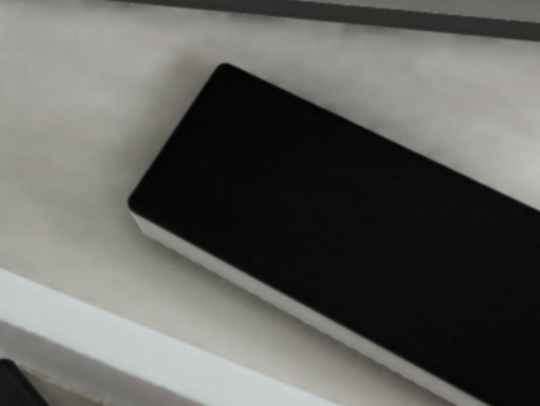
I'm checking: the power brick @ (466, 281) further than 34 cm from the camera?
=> No
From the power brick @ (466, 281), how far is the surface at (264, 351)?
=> ~7.3 cm
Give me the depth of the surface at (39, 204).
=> ~29.7 cm
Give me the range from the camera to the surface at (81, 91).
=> ~31.4 cm
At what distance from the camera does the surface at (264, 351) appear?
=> ~27.1 cm
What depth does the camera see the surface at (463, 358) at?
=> ~23.6 cm
